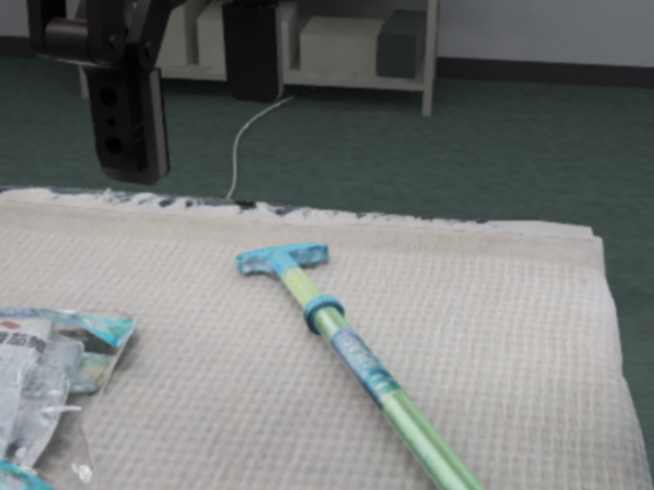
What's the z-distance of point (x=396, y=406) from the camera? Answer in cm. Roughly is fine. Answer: 62 centimetres
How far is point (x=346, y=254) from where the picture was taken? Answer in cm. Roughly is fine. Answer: 86 centimetres
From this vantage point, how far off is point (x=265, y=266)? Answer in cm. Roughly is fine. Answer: 82 centimetres
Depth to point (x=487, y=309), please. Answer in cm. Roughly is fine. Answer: 78 centimetres
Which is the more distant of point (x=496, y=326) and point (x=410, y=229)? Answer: point (x=410, y=229)
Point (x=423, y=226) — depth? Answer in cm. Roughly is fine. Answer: 92 centimetres
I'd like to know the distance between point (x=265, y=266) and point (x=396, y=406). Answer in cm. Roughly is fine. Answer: 24 centimetres
